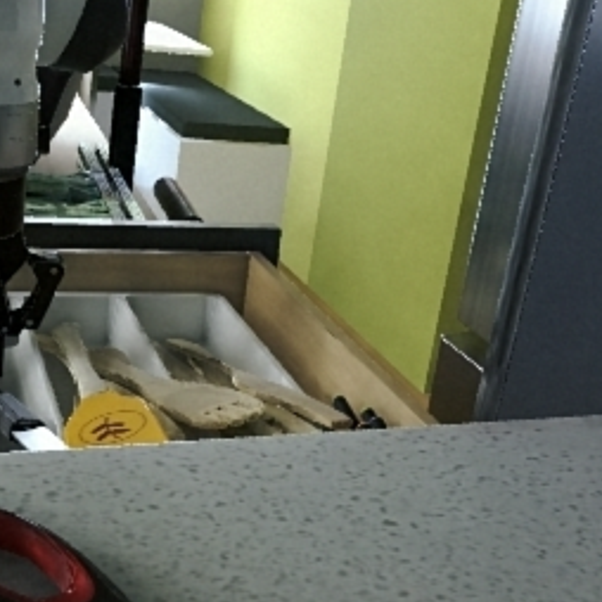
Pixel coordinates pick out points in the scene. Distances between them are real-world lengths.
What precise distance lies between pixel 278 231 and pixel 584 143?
42.9cm

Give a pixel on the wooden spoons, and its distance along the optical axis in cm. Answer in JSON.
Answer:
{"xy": [200, 408], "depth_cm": 66.4}

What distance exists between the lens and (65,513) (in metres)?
0.370

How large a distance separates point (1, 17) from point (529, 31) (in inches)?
13.78

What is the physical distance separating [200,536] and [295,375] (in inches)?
18.71

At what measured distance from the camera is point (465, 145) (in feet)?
8.237

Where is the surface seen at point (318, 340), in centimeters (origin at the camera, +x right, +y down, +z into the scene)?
(1.4, 3.1, 79.7)

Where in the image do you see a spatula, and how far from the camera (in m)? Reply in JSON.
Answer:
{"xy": [138, 423], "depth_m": 0.628}

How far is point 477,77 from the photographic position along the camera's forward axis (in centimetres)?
245.7

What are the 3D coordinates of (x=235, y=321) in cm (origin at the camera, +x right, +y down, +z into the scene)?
(-5.9, 1.8, 88.1)

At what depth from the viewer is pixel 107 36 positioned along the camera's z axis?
74.6 cm

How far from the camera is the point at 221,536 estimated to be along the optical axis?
371mm

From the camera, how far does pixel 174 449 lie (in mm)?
427

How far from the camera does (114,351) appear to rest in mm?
840

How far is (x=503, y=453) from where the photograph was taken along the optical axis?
0.469 meters
